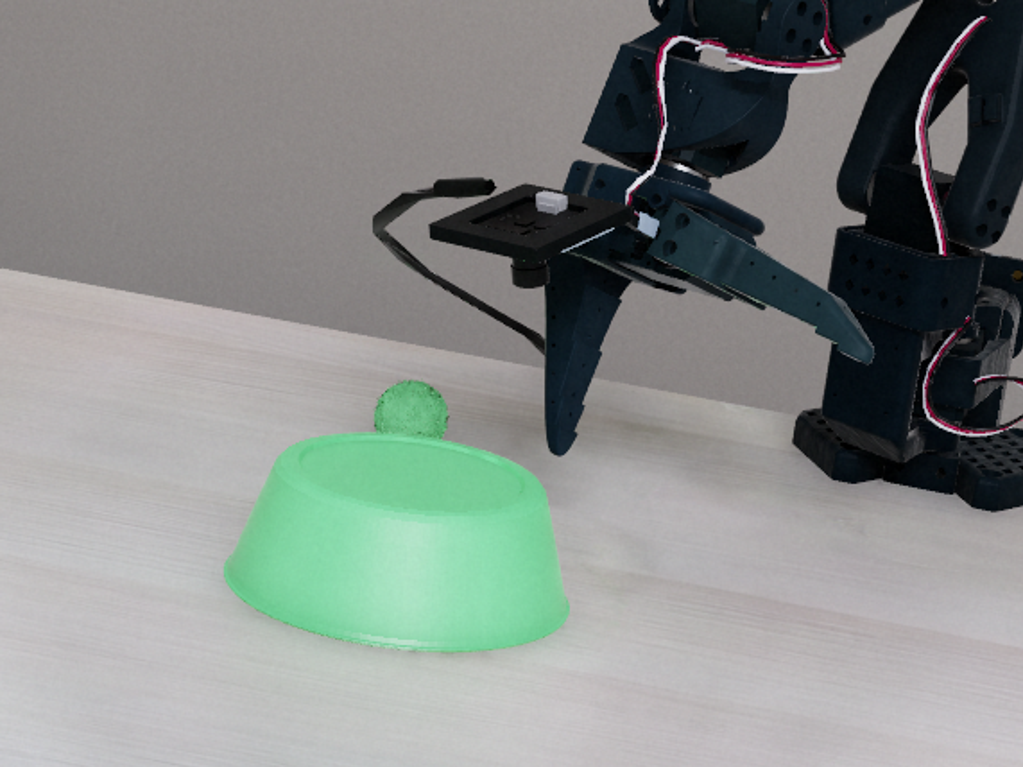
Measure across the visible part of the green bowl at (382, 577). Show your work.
Actual size ≈ 10.2 cm
Opposite edges: (245, 524), (558, 559)
Apparent size = √((558 - 245)² + (559 - 524)²) = 315 px
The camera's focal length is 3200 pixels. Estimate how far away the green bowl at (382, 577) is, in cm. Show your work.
Distance from the camera = focal length × actual size / apparent size = 3200 × 10.2 / 315 = 103.6 cm
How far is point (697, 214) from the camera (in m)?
1.074
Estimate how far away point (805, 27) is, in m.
1.091
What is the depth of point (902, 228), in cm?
120.4
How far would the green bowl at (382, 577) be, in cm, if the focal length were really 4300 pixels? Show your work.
Distance from the camera = focal length × actual size / apparent size = 4300 × 10.2 / 315 = 139.2 cm
